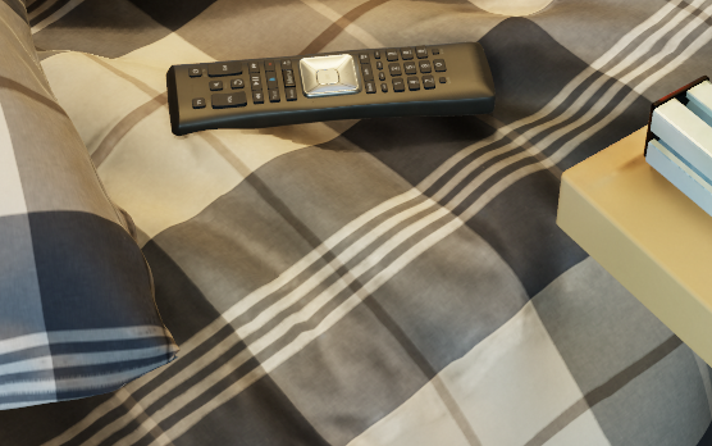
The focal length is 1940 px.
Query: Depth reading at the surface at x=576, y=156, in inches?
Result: 45.3 inches.
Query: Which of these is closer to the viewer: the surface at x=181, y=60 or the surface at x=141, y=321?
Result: The surface at x=141, y=321.
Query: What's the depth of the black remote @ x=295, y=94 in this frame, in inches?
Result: 44.7 inches.
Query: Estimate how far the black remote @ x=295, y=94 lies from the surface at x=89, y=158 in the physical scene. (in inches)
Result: 6.4 inches.
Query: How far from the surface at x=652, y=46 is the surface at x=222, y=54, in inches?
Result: 10.5 inches.
